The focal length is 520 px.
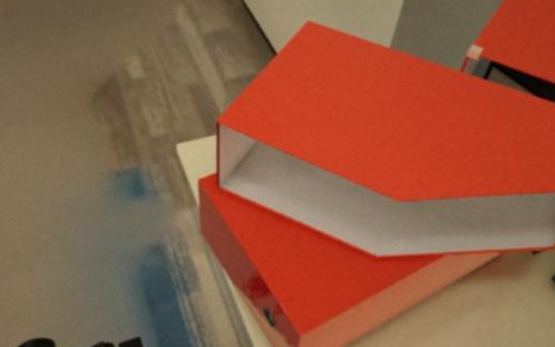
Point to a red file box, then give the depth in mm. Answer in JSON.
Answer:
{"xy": [284, 270], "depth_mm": 577}

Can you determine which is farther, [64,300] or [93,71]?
[93,71]

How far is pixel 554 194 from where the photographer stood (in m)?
0.68

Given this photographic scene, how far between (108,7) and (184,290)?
1560 millimetres

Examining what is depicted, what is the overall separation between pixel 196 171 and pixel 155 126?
1.18 m

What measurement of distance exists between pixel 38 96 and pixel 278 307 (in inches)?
69.51

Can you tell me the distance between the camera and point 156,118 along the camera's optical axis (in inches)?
77.72

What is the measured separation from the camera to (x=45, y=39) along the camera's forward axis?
223.5cm

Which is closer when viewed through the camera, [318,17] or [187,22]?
[318,17]

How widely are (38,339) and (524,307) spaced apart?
29.47 inches

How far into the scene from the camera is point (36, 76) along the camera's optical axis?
6.795 feet

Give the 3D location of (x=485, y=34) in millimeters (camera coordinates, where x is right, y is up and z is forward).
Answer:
(289, 193, 718)

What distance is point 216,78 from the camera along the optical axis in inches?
85.33

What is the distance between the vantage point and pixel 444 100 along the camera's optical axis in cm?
61.5

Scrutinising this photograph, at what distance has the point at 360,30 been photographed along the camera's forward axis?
1570 mm

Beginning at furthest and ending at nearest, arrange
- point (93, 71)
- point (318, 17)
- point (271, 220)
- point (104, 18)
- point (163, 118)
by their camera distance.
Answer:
point (104, 18)
point (93, 71)
point (163, 118)
point (318, 17)
point (271, 220)

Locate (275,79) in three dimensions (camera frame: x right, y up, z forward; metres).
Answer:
(-0.002, 0.112, 0.618)

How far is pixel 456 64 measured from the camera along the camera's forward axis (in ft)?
5.30
